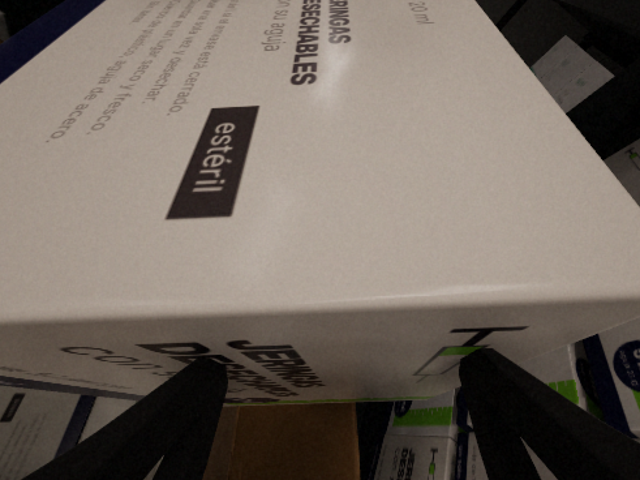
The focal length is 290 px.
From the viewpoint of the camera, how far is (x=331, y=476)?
29.3 centimetres

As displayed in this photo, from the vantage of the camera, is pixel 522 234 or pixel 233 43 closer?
pixel 522 234

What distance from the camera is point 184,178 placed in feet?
0.207

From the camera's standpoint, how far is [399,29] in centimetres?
9.0

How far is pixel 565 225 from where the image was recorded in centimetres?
4.7

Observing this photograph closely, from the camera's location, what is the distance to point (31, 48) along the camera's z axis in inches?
4.16

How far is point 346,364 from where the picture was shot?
89 mm

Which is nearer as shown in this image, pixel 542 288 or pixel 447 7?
pixel 542 288

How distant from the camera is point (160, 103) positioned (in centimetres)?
7.9

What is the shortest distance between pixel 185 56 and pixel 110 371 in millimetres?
98

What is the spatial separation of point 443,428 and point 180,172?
43.2 cm

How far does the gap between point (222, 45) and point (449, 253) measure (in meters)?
0.100

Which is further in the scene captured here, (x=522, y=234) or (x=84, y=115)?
(x=84, y=115)

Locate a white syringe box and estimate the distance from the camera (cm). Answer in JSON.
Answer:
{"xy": [365, 166], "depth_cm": 5.9}

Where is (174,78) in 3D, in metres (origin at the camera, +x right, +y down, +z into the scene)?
(-0.043, -0.049, 0.086)

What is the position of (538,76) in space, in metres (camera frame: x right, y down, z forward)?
(0.602, -0.449, 0.697)

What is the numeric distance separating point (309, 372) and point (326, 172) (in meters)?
0.071

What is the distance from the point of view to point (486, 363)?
6.7cm
